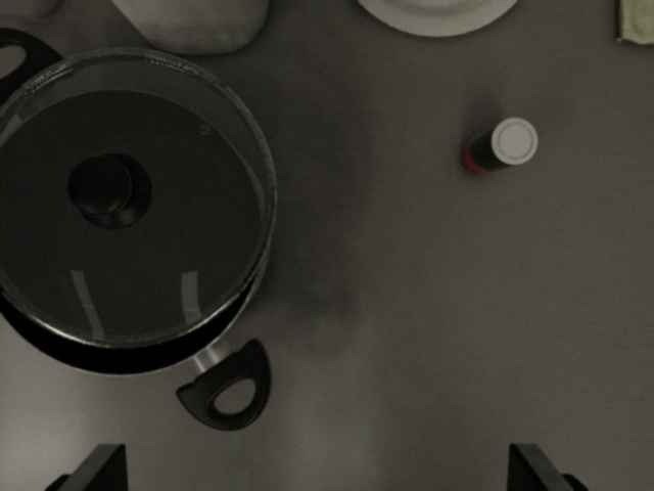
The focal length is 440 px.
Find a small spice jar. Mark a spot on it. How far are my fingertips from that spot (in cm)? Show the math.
Where the fingertips would meet: at (318, 449), depth ≈ 11.3 cm
Small spice jar: at (477, 165), depth ≈ 43.6 cm
Forward = object depth - fingertip depth = 43.6 - 11.3 = 32.3 cm
Right of the fingertips ≈ 15.2 cm
Down from the fingertips ≈ -13.3 cm
Total distance = sqrt(forward^2 + right^2 + down^2) = sqrt(32.3^2 + 15.2^2 + (-13.3)^2) = 38.1 cm
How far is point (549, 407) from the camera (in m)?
0.487
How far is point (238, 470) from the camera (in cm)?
48.2
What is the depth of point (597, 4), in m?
0.472
